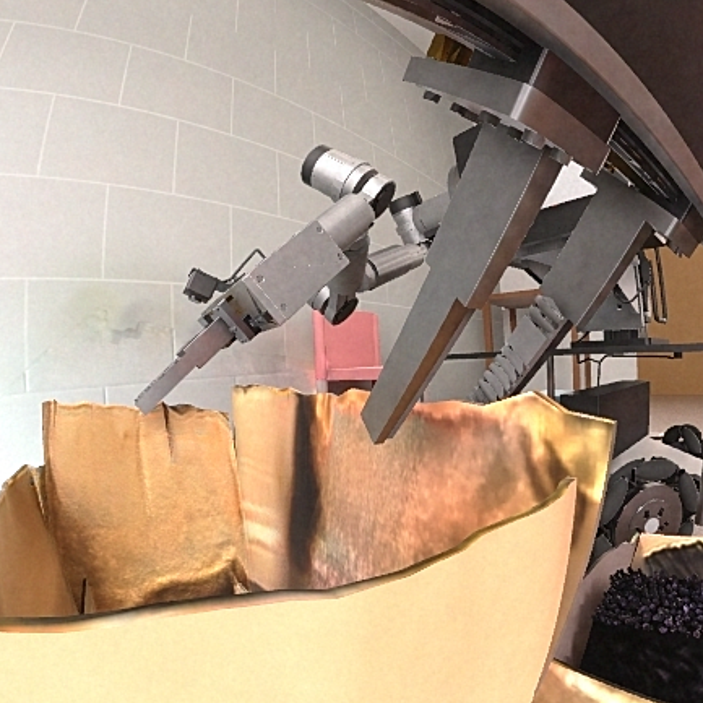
Prompt: Need the farther of the spot at (457, 47) and the spot at (536, 463) from the camera. Tell me briefly.
Response: The spot at (536, 463) is more distant.

Prompt: Work out how far the spot at (556, 598) is from the camera's viewpoint. Use millimeters. Tell me briefly.
Response: That's 82 mm.

Prompt: Which lies at the greater depth: the spot at (148, 556) or the spot at (200, 111)? Tell me briefly.
Response: The spot at (200, 111) lies farther out.

Prompt: At what distance from the camera does the spot at (604, 690) appear? Use millimeters. Tell me briefly.
Response: Approximately 112 mm.

Prompt: please estimate depth for the spot at (440, 468)
Use millimeters. Tell me briefly.
Response: The depth is 129 mm.

